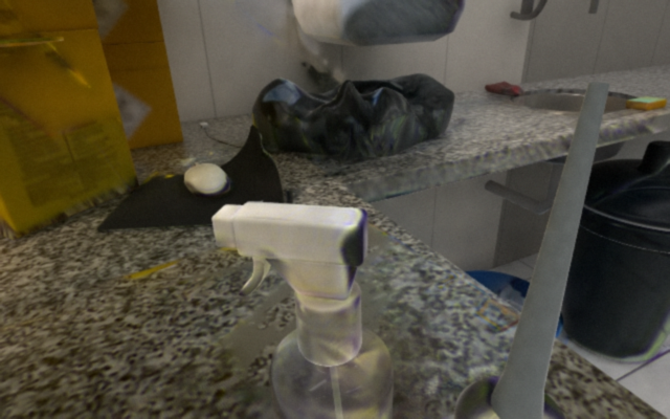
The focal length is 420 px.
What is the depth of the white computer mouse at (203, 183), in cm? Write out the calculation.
Physical size ≈ 5.0 cm
Edges: (193, 194), (220, 167)
Size in the image = √((220 - 193)² + (194 - 167)²) = 38 px
Distance = focal length × physical size / size in the image = 420 × 5.0 / 38 = 55.3 cm
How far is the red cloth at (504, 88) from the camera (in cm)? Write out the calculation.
Physical size ≈ 11.2 cm
Edges: (484, 86), (524, 90)
Size in the image = √((524 - 484)² + (90 - 86)²) = 40 px
Distance = focal length × physical size / size in the image = 420 × 11.2 / 40 = 117.6 cm
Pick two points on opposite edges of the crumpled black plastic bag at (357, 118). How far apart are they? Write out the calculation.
Physical size ≈ 37.6 cm
Edges: (253, 122), (451, 116)
Size in the image = √((451 - 253)² + (122 - 116)²) = 198 px
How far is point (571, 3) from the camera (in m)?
1.308
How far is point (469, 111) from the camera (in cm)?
101.4
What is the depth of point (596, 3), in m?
1.002
